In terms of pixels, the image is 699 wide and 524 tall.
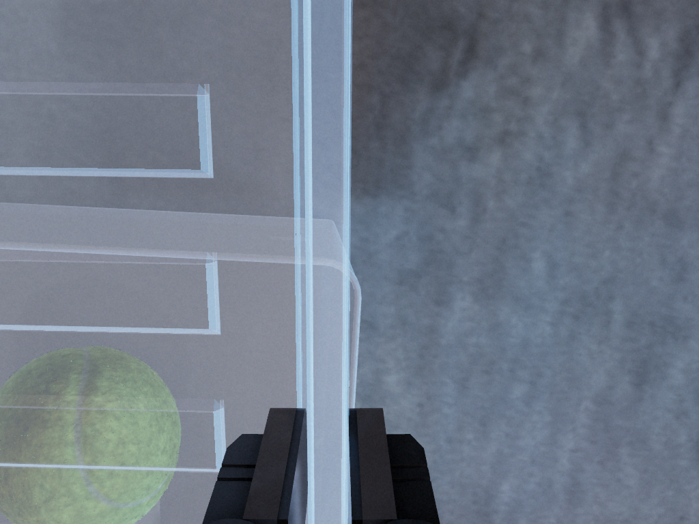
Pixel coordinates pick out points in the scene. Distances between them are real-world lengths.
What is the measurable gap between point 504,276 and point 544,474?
3.26 inches

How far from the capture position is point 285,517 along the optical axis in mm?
109

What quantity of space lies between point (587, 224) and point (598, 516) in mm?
119

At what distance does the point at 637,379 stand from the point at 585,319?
32mm

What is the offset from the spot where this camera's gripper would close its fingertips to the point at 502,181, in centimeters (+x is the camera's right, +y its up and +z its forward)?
(5.6, 6.7, 11.3)

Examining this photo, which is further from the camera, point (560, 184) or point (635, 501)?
point (635, 501)

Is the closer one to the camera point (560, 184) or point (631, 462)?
point (560, 184)

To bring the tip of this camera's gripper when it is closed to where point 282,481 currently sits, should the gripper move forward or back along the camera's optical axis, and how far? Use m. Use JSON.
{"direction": "back", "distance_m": 0.022}

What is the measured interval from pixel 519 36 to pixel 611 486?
0.568ft

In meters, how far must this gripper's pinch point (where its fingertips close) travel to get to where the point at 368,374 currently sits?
0.135

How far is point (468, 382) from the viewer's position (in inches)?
10.86

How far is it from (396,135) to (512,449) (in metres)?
0.128

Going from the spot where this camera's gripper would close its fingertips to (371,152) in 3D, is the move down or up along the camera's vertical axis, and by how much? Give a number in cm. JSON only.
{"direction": "up", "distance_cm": 7.6}

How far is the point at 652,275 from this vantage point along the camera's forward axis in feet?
0.865

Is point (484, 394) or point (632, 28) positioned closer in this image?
point (632, 28)

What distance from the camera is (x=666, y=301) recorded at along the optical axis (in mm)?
267

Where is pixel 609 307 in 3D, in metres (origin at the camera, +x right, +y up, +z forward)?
(0.093, -0.016, 0.267)

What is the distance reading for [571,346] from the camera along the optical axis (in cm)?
27.2

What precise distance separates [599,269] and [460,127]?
0.071 m

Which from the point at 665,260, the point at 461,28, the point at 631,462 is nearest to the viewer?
the point at 461,28

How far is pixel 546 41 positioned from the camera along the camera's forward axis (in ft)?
0.786

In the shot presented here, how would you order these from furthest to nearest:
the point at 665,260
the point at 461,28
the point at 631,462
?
the point at 631,462
the point at 665,260
the point at 461,28

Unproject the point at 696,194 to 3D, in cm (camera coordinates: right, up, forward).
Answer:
(11.8, 2.3, 25.5)

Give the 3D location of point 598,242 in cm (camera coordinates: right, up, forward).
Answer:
(8.6, 0.7, 26.0)

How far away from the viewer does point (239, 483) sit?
124mm

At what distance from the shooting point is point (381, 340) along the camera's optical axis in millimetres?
271

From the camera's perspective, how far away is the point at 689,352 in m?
0.272
